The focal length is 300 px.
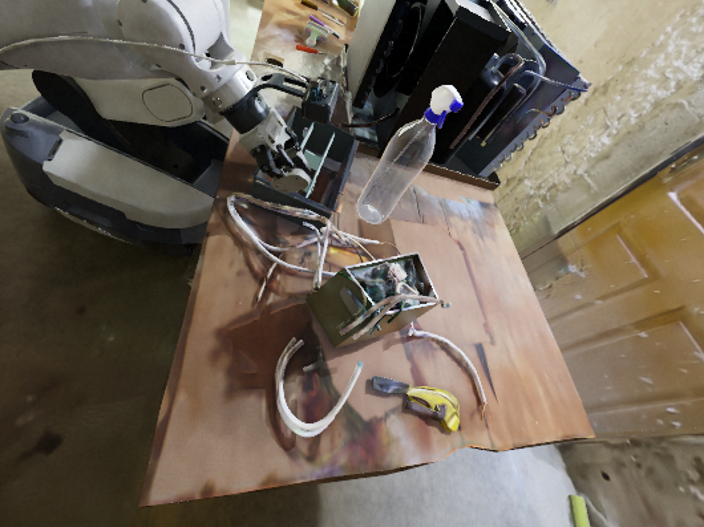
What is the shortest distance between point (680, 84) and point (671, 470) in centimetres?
141.8

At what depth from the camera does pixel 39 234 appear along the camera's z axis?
1086 millimetres

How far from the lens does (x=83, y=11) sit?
0.290m

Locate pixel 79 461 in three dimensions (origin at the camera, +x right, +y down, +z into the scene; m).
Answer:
(-0.751, 0.537, 0.868)

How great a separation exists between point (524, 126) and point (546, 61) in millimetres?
148

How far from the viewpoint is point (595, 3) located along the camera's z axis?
1417 millimetres

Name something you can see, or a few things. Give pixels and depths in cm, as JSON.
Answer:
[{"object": "clear spray bottle", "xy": [392, 174], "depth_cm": 55.3}]

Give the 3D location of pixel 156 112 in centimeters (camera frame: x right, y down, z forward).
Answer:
(-57.0, -44.9, 86.0)

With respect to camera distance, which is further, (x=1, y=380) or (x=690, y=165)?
(x=690, y=165)

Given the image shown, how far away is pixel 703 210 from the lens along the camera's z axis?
104.4 centimetres

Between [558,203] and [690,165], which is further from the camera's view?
[558,203]

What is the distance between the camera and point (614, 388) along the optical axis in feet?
4.144

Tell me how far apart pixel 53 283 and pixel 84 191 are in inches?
14.60

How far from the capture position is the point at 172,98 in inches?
32.05

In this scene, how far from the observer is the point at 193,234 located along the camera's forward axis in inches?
42.91

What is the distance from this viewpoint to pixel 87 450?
88.3 cm

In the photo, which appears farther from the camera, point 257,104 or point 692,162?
point 692,162

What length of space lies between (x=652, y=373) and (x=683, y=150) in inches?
33.12
